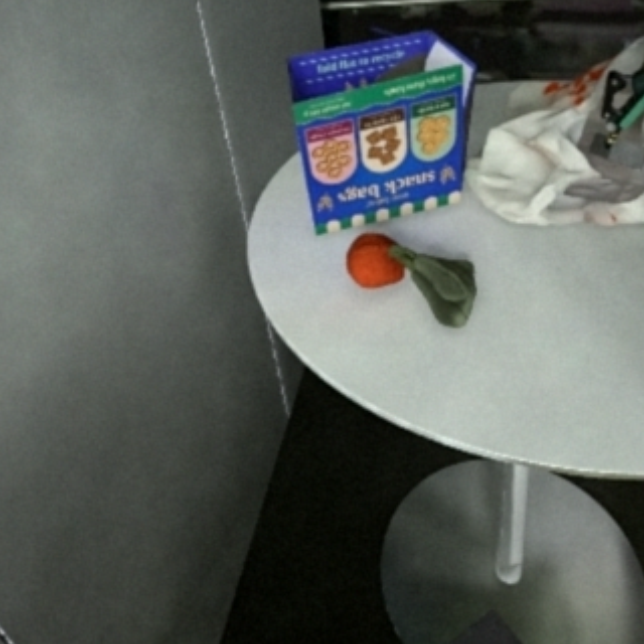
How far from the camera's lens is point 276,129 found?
71.51 inches

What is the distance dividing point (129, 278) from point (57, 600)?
0.479 metres

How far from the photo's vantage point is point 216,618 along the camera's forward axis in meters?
1.677

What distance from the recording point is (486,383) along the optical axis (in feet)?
2.516

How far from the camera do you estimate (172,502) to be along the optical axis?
137.9 cm

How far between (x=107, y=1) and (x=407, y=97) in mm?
503

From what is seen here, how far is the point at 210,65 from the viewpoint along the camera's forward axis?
53.21 inches

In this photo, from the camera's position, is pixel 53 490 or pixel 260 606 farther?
pixel 260 606

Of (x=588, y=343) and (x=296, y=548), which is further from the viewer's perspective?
(x=296, y=548)

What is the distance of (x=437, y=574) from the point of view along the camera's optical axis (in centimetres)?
176.2

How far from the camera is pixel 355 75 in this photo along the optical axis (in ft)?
3.249

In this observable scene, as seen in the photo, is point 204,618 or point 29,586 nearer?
point 29,586

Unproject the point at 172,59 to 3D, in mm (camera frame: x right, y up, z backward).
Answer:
(-283, 498, -1183)

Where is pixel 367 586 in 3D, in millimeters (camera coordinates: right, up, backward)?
(107, -621, -1771)

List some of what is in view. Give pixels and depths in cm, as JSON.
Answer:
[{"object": "green plush toy", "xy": [445, 276], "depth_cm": 82.8}, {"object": "blue box", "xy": [367, 153], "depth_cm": 91.5}]

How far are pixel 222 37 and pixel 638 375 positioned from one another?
1.099 metres

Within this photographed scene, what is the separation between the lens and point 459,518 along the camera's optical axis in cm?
185.6

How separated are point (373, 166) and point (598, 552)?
1266 millimetres
